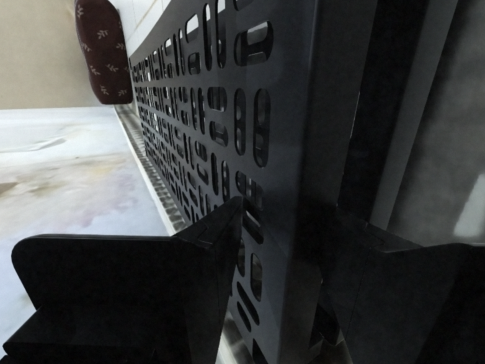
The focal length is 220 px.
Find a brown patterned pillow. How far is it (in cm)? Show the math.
Location: (103, 72)
Opposite edges: (82, 52), (125, 44)
Size in pixels = √((125 − 82)² + (52 − 44)²) = 44 px
Physical size ≈ 20.5 cm
Distance from the camera = focal length × physical size ÷ size in pixels = 220 × 20.5 ÷ 44 = 102.5 cm
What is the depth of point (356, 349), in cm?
6.5
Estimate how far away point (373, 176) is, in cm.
9.8
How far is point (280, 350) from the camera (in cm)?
10.5
